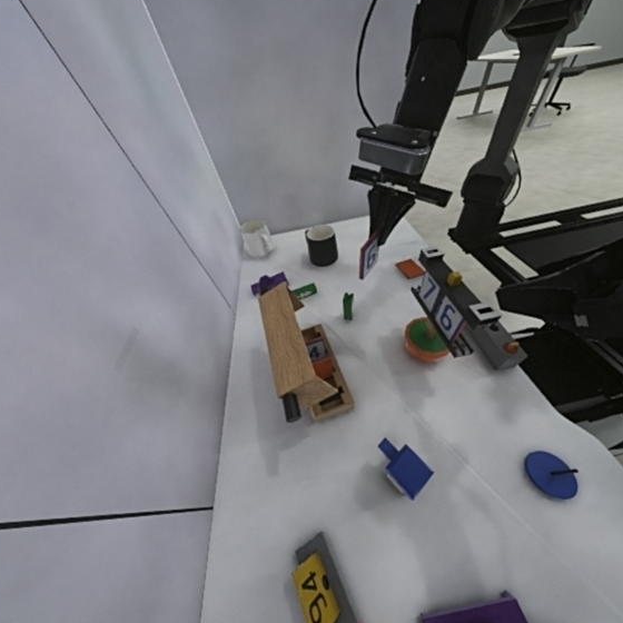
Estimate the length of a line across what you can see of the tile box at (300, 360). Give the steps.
Physical span ≈ 24.2 cm
Endpoints: (272, 288), (323, 419)
Span in pixels = √((323 - 272)² + (419 - 288)²) = 141 px
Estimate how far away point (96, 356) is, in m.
0.215
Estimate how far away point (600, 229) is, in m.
0.624
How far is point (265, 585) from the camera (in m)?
0.280
